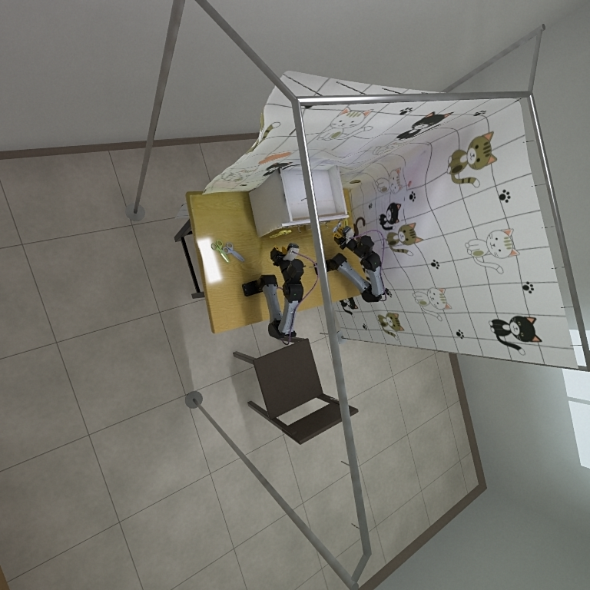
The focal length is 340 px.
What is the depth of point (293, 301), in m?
1.509
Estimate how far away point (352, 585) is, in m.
0.788
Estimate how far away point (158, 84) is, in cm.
96.3
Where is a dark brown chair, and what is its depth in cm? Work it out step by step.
Pixel: (293, 366)
Edges: (269, 353), (310, 439)
Size in pixels = sqrt((310 - 269)^2 + (439 - 353)^2) = 95 px
True size: about 58.1 cm
Depth = focal length * true size / size in pixels = 340 * 58.1 / 95 = 207.9 cm
